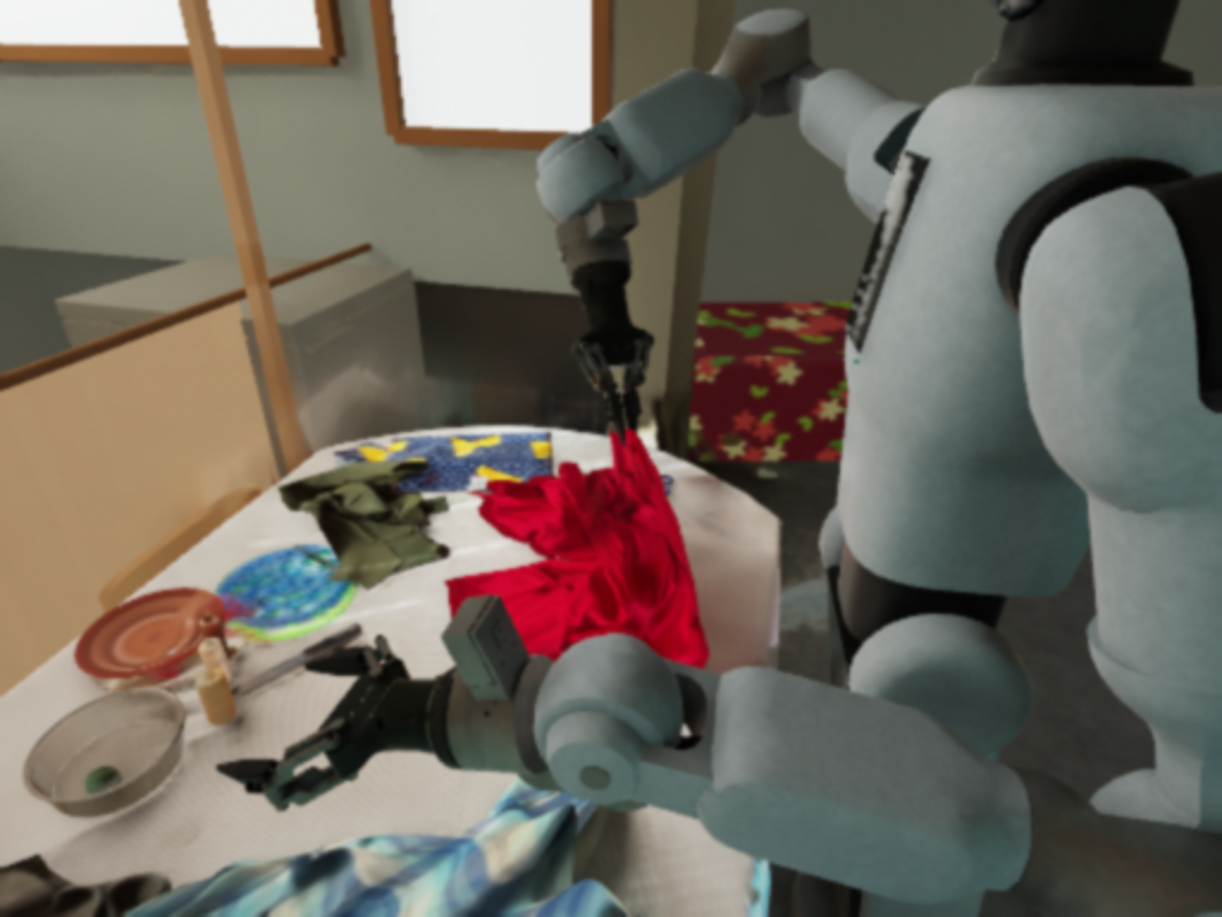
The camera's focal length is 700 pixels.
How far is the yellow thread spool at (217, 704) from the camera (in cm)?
68.7
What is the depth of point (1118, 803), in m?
0.434
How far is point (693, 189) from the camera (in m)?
1.447
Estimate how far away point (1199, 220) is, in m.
0.289
